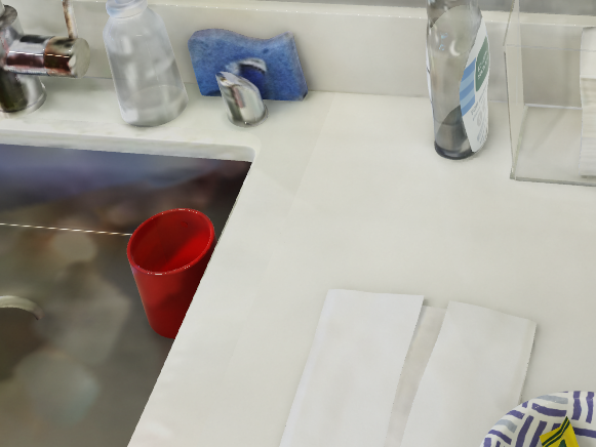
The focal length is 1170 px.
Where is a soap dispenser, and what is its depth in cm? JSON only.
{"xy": [138, 96], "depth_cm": 117.6}
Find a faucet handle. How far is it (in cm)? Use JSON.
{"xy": [64, 59], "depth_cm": 117.2}
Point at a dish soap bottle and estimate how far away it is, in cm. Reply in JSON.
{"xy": [460, 82], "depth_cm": 106.6}
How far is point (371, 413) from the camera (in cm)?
90.4
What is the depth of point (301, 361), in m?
0.951
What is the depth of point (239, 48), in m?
1.194
